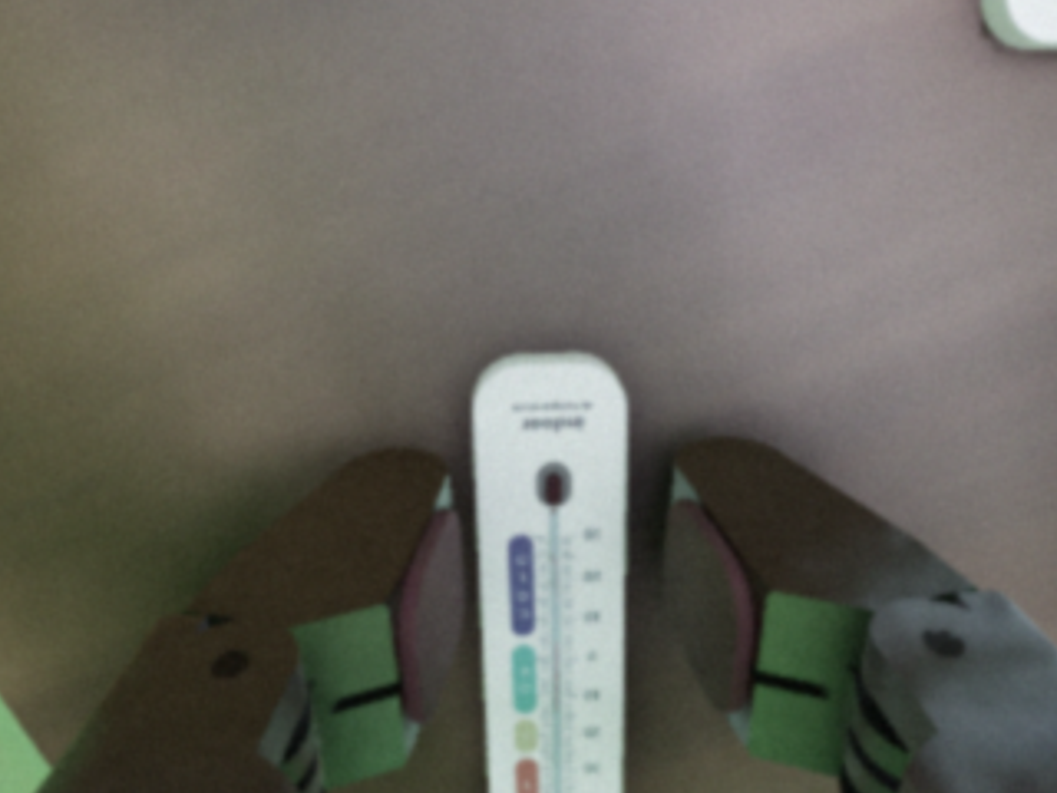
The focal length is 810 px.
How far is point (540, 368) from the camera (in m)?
0.158
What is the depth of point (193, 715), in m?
0.097
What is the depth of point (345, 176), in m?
0.156
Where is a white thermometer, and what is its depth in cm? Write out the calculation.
Pixel: (566, 451)
Edge pixels: (482, 641), (624, 641)
Apparent span = 624 − 482 = 142 px
Real span ≈ 3.1 cm
Distance from the camera = focal length × real span / apparent span = 810 × 3.1 / 142 = 17.7 cm
